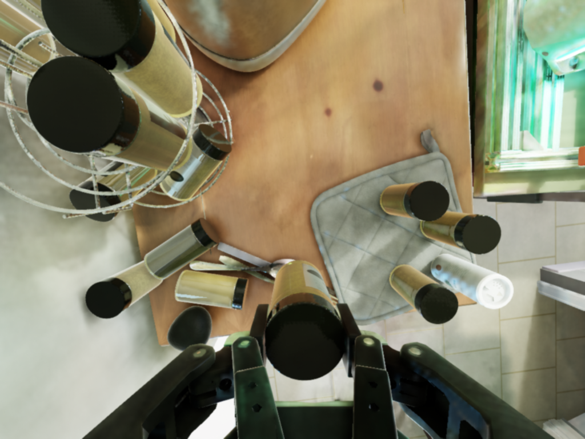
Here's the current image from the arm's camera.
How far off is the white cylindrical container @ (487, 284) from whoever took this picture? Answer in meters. 0.280 meters
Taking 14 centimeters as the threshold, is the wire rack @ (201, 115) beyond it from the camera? Yep
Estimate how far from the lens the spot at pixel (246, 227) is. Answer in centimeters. 36.5 centimeters
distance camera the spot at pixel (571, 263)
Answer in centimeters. 130.4 centimeters
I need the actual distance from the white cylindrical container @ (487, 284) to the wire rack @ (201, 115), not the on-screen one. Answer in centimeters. 41.1 centimeters
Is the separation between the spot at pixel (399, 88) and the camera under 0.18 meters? Nope
